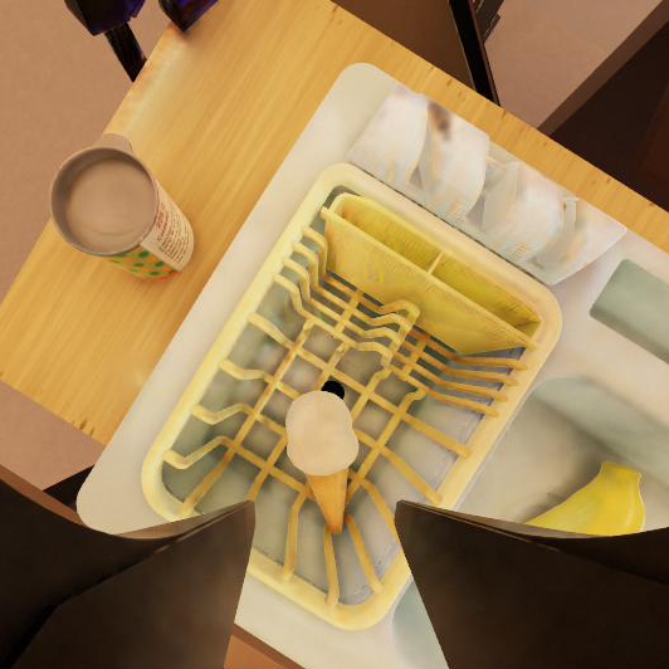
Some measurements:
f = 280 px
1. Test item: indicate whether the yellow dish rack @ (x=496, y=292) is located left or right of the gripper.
Right.
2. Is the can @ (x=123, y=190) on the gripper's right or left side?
Left.
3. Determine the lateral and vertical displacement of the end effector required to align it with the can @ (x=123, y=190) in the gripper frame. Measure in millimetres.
Left 117 millimetres, then up 129 millimetres.
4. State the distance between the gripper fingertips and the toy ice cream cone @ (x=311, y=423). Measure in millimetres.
Around 43 millimetres.
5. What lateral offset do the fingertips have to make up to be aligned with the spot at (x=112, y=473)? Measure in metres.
Left 0.101 metres.
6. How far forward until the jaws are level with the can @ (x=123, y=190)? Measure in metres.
Around 0.115 metres.
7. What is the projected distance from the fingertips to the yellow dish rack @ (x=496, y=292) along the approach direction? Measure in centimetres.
Around 5.3 centimetres.
